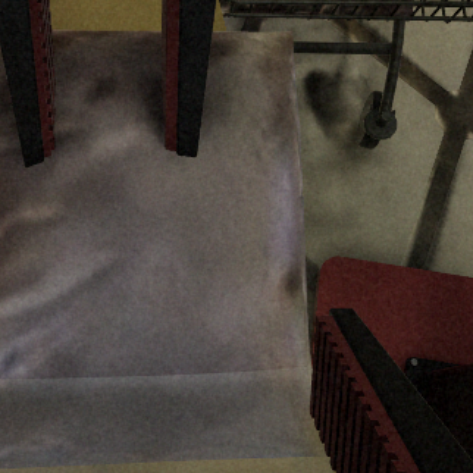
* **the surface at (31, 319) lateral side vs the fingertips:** Left
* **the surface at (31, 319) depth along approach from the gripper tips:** 4.1 centimeters
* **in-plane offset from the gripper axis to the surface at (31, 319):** 2.3 centimeters left, 1.6 centimeters down
